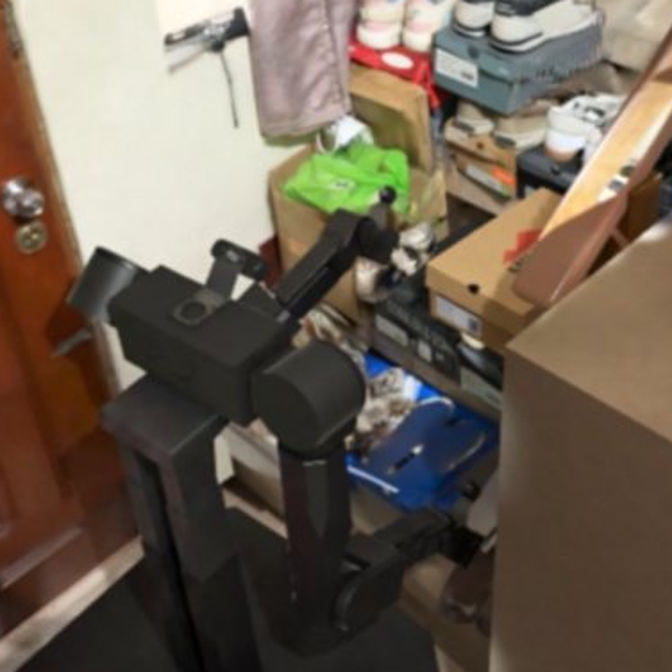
- quick q: pixel [74, 401] under 5 ft from the cam? Answer in JSON.
- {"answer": false}
- What's the depth of the green bag at pixel [345, 184] in this frame (feet)? Answer in JSON.
- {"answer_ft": 7.1}
- Find the depth of pixel [431, 224]. [feet] Answer in JSON.
- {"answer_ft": 7.8}
- Where along the depth axis is pixel [231, 279], counting from the camera (feet)? Answer in JSON.
- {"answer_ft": 5.3}
- How far off is pixel [352, 127] from whoever took this picture (feet)? Answer in JSON.
- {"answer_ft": 7.6}
- does pixel [342, 365] exceed 2 ft in distance from the camera
Answer in JSON.
- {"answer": true}
- What's the camera depth reading for pixel [75, 671] (feet)? Answer in JSON.
- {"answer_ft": 6.8}
